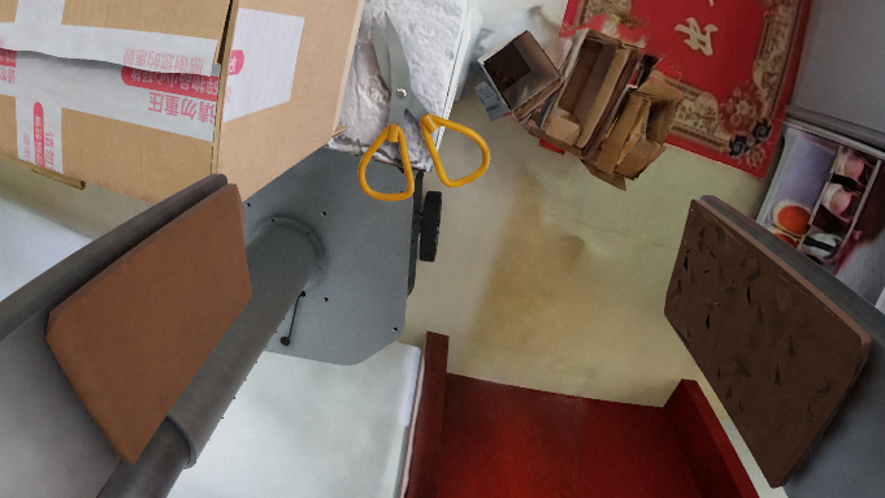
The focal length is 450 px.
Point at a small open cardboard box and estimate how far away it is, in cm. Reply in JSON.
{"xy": [521, 63], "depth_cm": 117.5}
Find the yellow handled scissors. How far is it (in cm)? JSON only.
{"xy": [390, 55], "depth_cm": 38.3}
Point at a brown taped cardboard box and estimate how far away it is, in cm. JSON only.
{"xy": [55, 33], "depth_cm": 14.6}
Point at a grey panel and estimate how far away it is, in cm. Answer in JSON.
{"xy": [850, 135], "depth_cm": 83.1}
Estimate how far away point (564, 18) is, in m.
1.124
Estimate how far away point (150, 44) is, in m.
0.149
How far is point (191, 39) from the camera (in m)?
0.150
